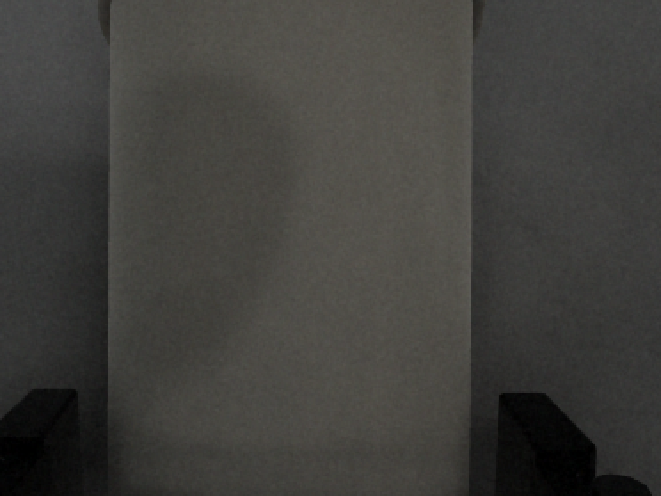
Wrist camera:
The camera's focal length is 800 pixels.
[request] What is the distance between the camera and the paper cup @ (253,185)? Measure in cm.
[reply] 10.1 cm.
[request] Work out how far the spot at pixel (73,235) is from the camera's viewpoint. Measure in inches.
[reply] 6.1 in.
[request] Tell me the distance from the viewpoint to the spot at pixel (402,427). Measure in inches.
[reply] 3.9 in.
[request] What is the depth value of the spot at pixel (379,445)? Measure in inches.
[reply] 3.8 in.
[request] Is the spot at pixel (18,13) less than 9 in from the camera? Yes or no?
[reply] Yes.
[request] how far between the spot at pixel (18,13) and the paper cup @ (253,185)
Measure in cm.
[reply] 10.9 cm.
